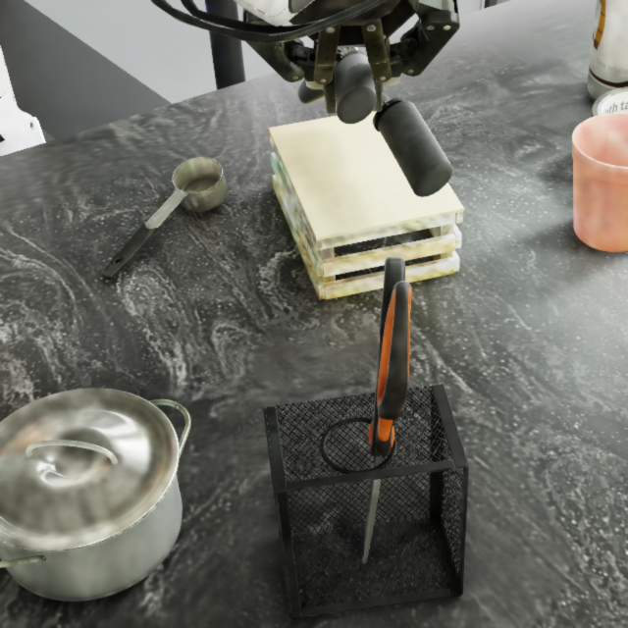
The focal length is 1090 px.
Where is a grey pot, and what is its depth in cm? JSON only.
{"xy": [52, 573], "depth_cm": 59.5}
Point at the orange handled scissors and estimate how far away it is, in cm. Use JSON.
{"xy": [381, 427], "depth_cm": 51.4}
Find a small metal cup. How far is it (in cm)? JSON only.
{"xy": [188, 183], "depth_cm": 91.7}
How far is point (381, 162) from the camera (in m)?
0.830
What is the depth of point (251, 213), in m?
0.891
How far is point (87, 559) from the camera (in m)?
0.588
